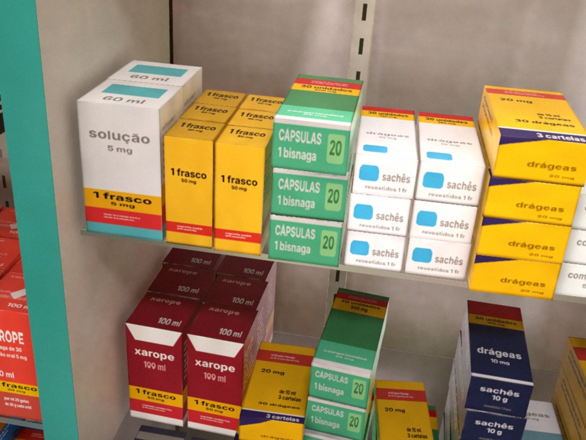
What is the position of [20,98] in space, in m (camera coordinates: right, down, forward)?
(-0.182, -0.081, 0.483)

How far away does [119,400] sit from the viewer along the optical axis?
723 millimetres

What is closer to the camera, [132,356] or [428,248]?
[428,248]

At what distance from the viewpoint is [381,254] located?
0.531 m

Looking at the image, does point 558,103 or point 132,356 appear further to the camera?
point 132,356

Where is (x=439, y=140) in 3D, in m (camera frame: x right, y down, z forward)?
(0.108, -0.059, 0.533)

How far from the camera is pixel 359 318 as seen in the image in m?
0.663

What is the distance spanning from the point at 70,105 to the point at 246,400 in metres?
0.296

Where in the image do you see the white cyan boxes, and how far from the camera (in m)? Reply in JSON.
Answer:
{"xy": [380, 247], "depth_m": 0.529}

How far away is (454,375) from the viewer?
0.680 metres

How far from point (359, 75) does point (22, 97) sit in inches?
13.82

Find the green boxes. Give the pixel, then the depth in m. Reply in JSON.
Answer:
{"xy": [332, 411], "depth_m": 0.618}

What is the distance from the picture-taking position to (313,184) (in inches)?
20.08

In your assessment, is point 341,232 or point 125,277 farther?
point 125,277

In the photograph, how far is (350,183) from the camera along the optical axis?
0.587m

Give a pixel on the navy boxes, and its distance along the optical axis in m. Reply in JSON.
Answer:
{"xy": [474, 404], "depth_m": 0.580}

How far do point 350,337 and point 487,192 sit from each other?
21.0 cm

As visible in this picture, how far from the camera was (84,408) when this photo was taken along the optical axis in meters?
0.627

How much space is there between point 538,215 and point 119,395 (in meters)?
0.449

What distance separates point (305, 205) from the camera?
51.8cm
